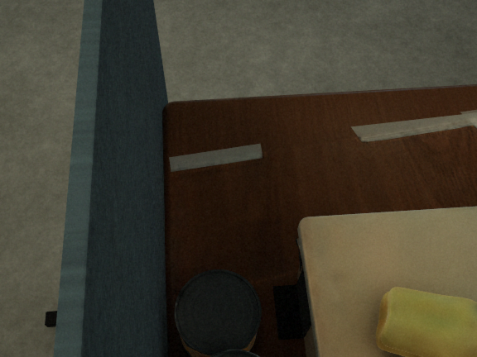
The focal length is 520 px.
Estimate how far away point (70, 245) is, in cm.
16.8
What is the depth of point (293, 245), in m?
0.471
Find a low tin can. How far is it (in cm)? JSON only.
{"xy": [205, 303], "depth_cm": 39.1}
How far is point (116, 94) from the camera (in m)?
0.247
